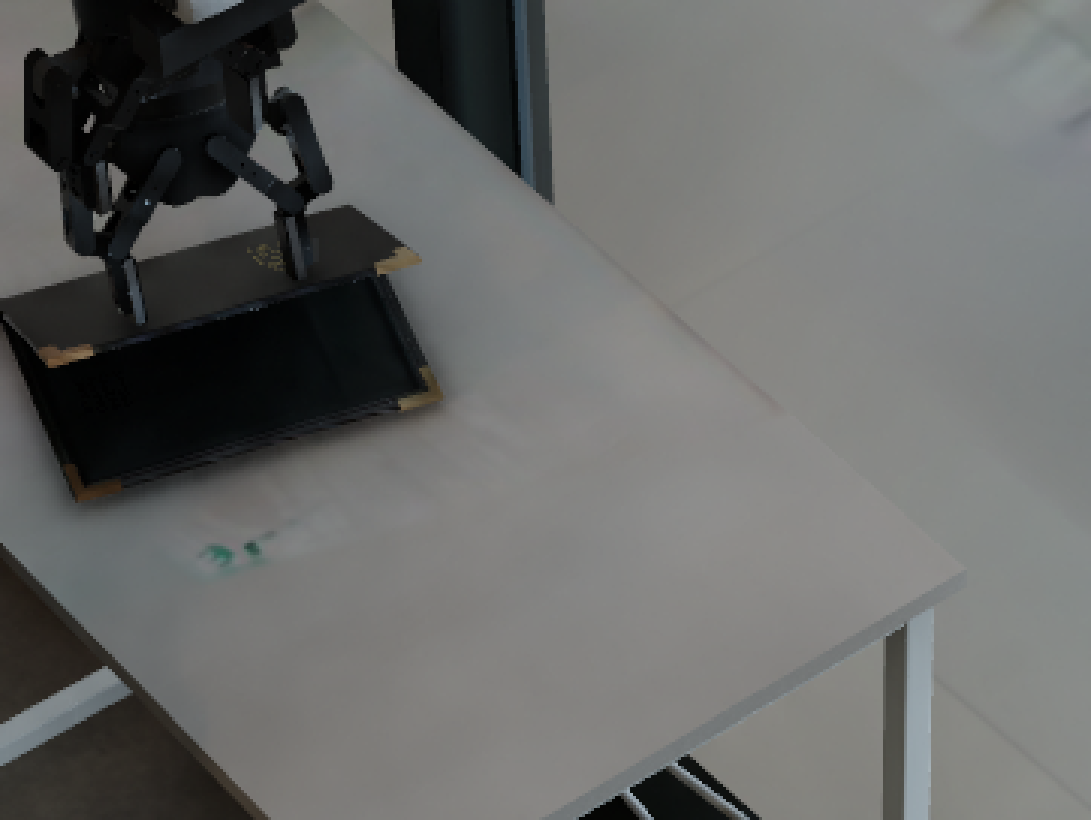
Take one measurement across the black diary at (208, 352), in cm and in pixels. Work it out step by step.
Actual size ≈ 21.6 cm
Endpoints: (33, 403), (397, 299)
Apparent size = √((397 − 33)² + (403 − 299)²) = 379 px
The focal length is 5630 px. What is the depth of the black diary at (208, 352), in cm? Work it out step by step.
Depth = focal length × actual size / apparent size = 5630 × 21.6 / 379 = 320.9 cm
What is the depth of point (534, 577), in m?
3.06
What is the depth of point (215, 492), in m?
3.11
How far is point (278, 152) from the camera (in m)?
3.31
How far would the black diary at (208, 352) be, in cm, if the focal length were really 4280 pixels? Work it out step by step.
Depth = focal length × actual size / apparent size = 4280 × 21.6 / 379 = 243.9 cm
